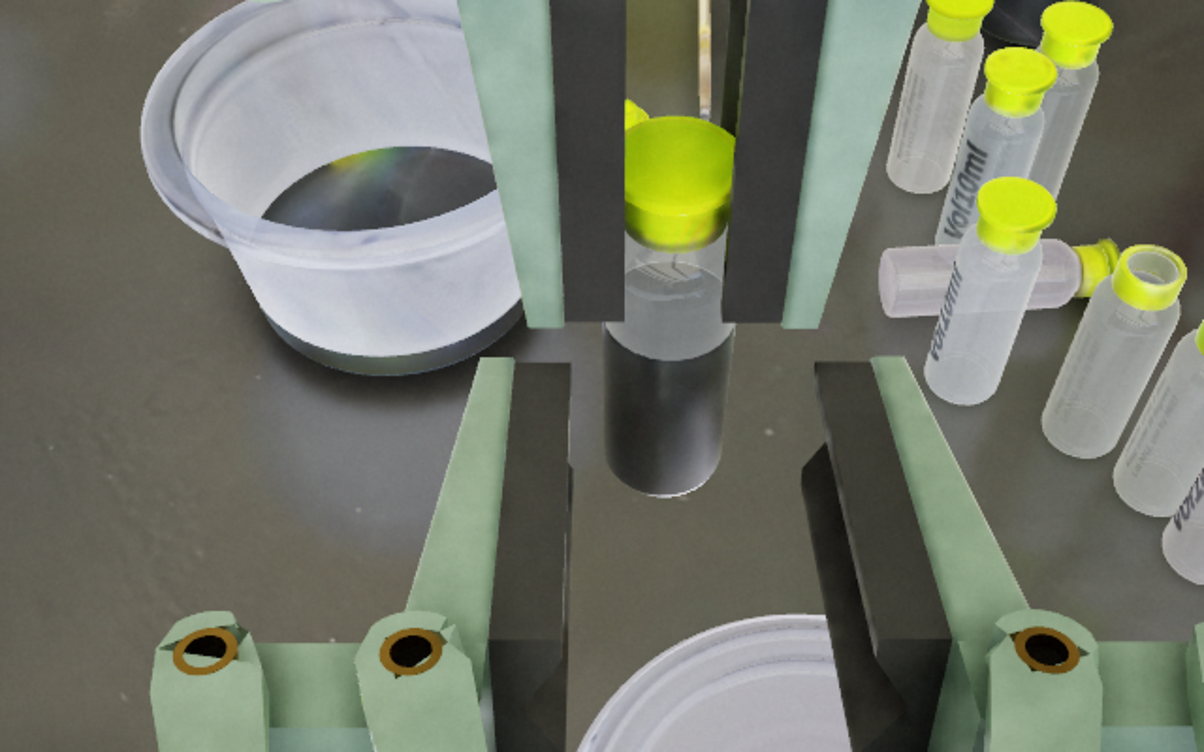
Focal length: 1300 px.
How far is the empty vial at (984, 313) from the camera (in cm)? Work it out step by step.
Physical size ≈ 1.7 cm
Opposite edges: (942, 301), (1019, 323)
Apparent size = √((1019 − 942)² + (323 − 301)²) = 80 px
Depth = focal length × physical size ÷ apparent size = 1300 × 1.7 ÷ 80 = 27.6 cm
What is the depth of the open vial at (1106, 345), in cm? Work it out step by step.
Physical size ≈ 1.8 cm
Opposite edges: (1076, 331), (1153, 369)
Apparent size = √((1153 − 1076)² + (369 − 331)²) = 86 px
Depth = focal length × physical size ÷ apparent size = 1300 × 1.8 ÷ 86 = 27.2 cm
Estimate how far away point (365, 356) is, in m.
0.314
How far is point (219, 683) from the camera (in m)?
0.120
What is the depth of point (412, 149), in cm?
36.2
